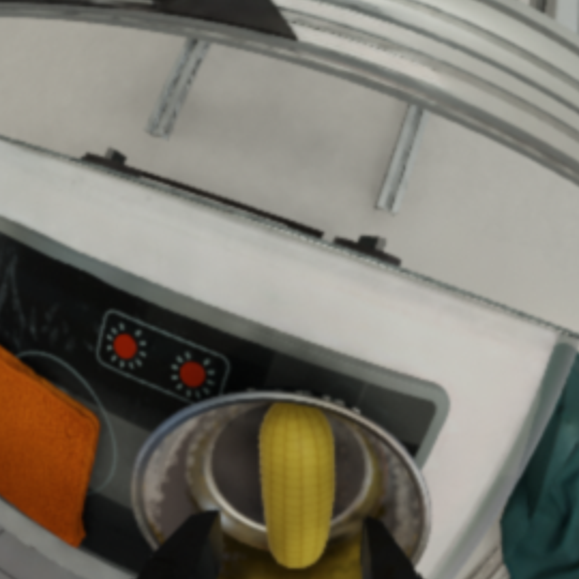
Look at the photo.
Please give distance of the yellow corn at x=286, y=496 from the orange cloth at x=31, y=427.

Estimated: 0.149 m.

Please give distance of the point at x=54, y=490 from the point at x=185, y=505.

Estimated: 0.091 m.

Please give distance of the point at x=106, y=213 from the point at x=337, y=327.

Estimated: 0.125 m.

Please give distance of the point at x=91, y=352 from the point at x=273, y=372.

Estimated: 0.093 m.

Compare the depth of the orange cloth at x=31, y=427 and the yellow corn at x=286, y=496; which is closer to the camera?

Pretty sure it's the yellow corn.

Camera-to-point at x=24, y=573 range?

Approximately 0.177 m.

Looking at this photo, what's the depth of the point at x=185, y=505?

It's about 0.165 m away.

Need depth of the point at x=91, y=352 from the camera.

Roughly 0.179 m from the viewpoint.

